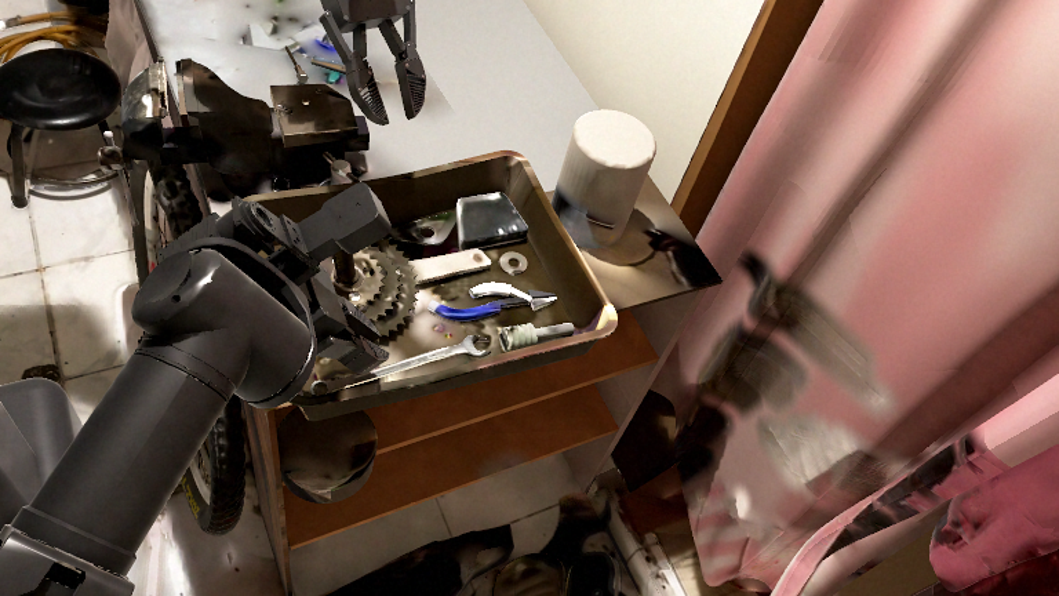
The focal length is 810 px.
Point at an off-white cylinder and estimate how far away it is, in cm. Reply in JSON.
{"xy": [615, 159], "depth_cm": 100.3}
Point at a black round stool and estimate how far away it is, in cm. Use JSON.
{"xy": [47, 102], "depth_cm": 176.8}
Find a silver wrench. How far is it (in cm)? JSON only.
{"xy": [469, 351], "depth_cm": 97.2}
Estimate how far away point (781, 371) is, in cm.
121.1
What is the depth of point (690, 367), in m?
1.448
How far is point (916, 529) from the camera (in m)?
1.097
